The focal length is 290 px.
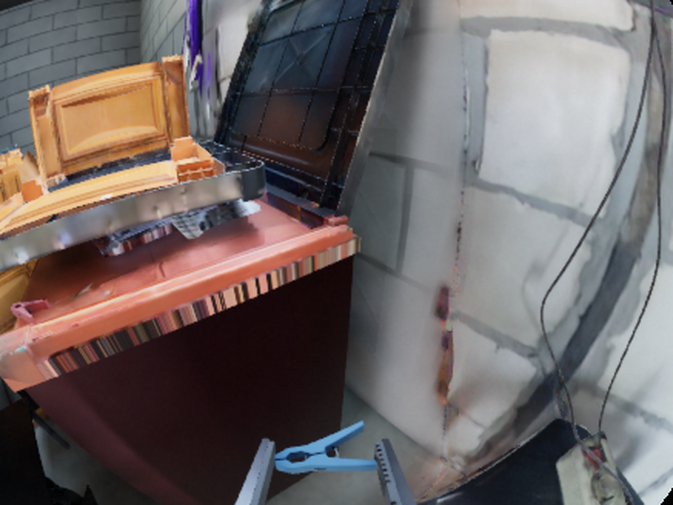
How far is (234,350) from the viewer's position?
0.278 meters

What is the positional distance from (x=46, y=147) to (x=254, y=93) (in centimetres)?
50.5

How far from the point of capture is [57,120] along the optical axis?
0.380m

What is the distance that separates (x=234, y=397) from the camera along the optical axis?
0.997 feet

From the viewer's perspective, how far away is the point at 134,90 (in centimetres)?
46.8

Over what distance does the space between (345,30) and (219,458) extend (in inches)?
25.35

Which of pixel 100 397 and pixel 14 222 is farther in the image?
pixel 14 222

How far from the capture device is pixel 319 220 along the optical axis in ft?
1.086

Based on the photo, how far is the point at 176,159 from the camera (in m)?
0.469

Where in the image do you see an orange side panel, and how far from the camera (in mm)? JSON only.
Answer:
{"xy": [125, 100], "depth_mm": 467}

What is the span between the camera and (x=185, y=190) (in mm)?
249

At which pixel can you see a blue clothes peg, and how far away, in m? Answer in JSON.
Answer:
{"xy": [325, 462], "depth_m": 0.123}

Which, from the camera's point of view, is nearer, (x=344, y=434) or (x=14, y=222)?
(x=344, y=434)

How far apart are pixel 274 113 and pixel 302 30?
165mm

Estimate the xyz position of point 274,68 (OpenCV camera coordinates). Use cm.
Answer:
(-11.1, -33.9, 45.6)

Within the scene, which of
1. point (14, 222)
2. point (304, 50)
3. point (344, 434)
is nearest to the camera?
point (344, 434)

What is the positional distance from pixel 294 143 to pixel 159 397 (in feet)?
1.213

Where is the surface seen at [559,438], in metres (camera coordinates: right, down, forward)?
(0.280, 0.231, 0.236)

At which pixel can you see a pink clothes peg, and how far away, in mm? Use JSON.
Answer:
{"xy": [20, 308], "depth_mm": 157}

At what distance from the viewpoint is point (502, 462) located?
9.04 inches
